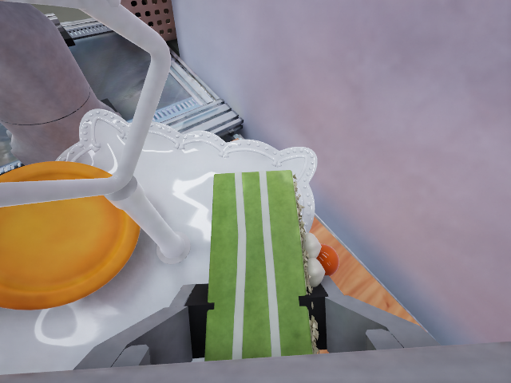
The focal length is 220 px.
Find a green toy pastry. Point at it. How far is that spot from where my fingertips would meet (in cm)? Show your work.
Where the fingertips would meet: at (257, 295), depth ≈ 8.9 cm
Green toy pastry: at (255, 239), depth ≈ 7.8 cm
Forward = object depth − fingertip depth = 7.8 − 8.9 = -1.1 cm
Right of the fingertips ≈ -0.1 cm
Down from the fingertips ≈ -2.5 cm
Distance = √(forward² + right² + down²) = √((-1.1)² + (-0.1)² + (-2.5)²) = 2.7 cm
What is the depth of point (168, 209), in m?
0.131
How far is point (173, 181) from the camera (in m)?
0.140
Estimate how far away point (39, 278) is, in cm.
8.8
